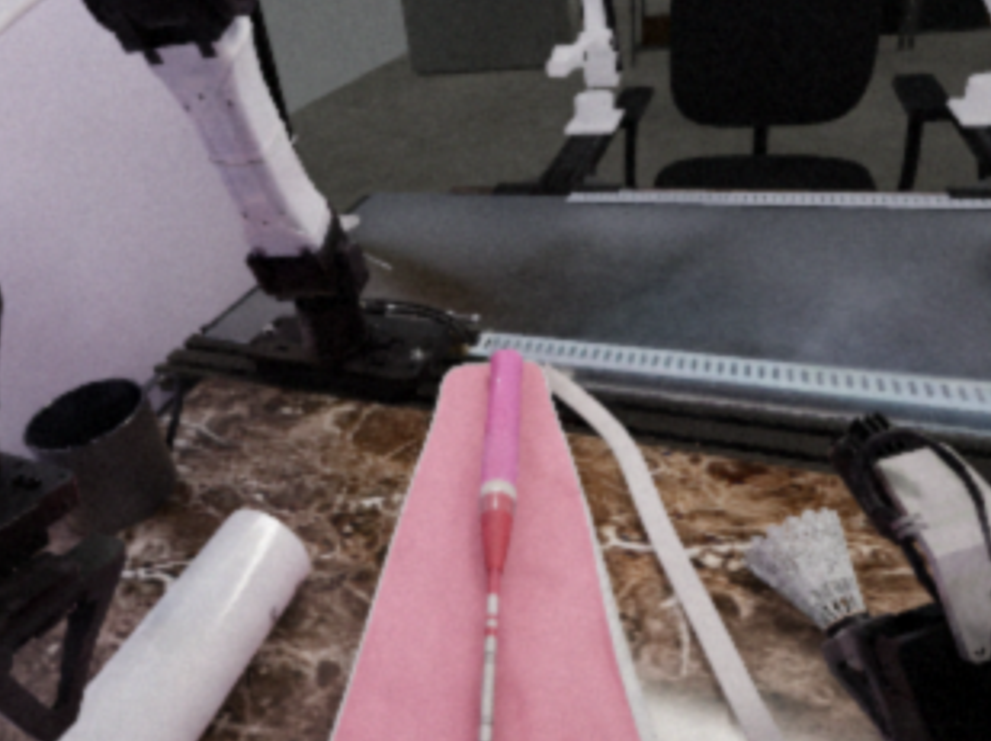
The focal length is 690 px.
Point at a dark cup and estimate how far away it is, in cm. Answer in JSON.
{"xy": [123, 453], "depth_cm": 52.4}
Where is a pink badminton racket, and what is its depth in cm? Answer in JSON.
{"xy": [501, 412], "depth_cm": 51.8}
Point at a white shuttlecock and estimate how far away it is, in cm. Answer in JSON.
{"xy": [822, 569], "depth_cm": 38.7}
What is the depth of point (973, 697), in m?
0.265
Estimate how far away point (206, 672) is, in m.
0.377
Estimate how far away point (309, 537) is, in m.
0.513
